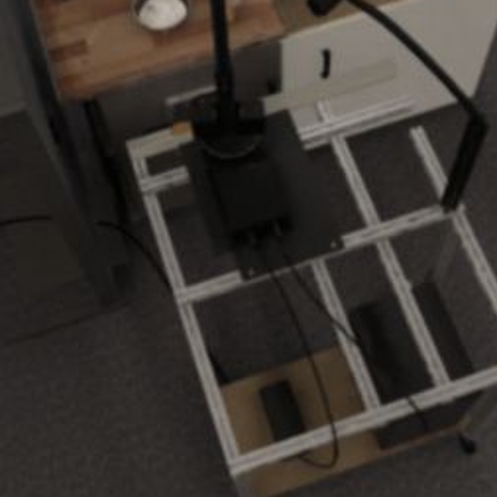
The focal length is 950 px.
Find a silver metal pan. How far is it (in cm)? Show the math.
Pixel: (164, 8)
Endpoints: (134, 14), (190, 3)
Apparent span = √((190 - 134)² + (14 - 3)²) = 57 px
Physical span ≈ 9.8 cm
Distance from the camera = focal length × physical span / apparent span = 950 × 9.8 / 57 = 163.3 cm
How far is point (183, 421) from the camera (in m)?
1.910
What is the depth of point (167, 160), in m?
1.880
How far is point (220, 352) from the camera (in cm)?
196.9
